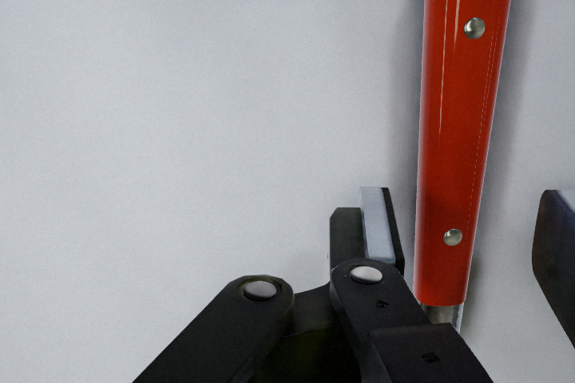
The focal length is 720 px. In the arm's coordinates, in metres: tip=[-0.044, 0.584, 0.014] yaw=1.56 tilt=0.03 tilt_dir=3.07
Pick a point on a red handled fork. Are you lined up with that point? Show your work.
Red handled fork: pixel (445, 123)
Where the gripper would land: (453, 214)
Error right in the image ≈ -0.004 m
Error up in the image ≈ 0.023 m
Image right, in the arm's axes = (cos(yaw), sin(yaw)) = (cos(1.56), sin(1.56)) = (0.011, 1.000)
Image up, in the arm's axes = (-sin(yaw), cos(yaw)) = (-1.000, 0.011)
Move = error right × image right + error up × image up = -0.004 × (0.011, 1.000) + 0.023 × (-1.000, 0.011) = (-0.023, -0.004) m
Goal = tip + move = (-0.044, 0.584) + (-0.023, -0.004) = (-0.067, 0.580) m
Distance to move = √((-0.023)² + (-0.004)²) = 0.023 m
Lined up (within 0.02 m)? 0.023 ≥ 0.02, so no
